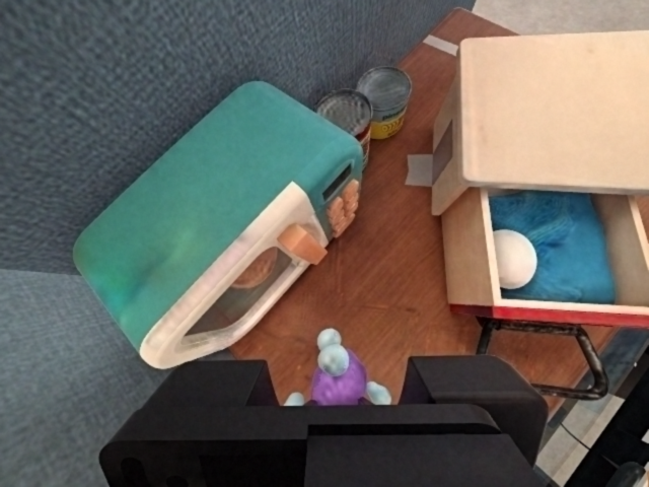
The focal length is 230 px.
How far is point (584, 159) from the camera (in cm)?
17.4
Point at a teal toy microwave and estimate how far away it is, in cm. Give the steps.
Location: (279, 167)
Edge pixels: (118, 326), (332, 122)
Apparent span = sqrt((332 - 118)^2 + (326 - 122)^2) = 296 px
Real span: about 19.0 cm
Distance = focal length * real span / apparent span = 230 * 19.0 / 296 = 14.8 cm
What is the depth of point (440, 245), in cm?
27.1
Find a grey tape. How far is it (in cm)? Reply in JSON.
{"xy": [435, 162], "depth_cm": 28.1}
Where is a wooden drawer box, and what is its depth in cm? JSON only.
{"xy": [505, 89], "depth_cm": 19.6}
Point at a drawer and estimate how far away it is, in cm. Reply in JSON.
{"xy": [623, 236], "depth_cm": 18.2}
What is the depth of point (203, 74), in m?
0.167
